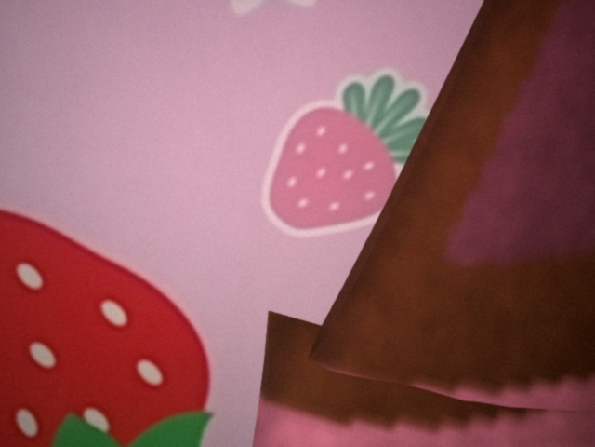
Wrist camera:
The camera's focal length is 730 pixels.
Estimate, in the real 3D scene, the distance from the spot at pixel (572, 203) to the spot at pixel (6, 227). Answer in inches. 13.6 inches
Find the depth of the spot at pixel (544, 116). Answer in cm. 8.8 centimetres
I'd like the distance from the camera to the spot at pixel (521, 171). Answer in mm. 89 millimetres
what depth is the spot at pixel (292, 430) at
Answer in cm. 8.9 centimetres
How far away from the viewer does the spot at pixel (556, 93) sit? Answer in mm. 88 millimetres
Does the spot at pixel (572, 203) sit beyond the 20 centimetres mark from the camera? Nope
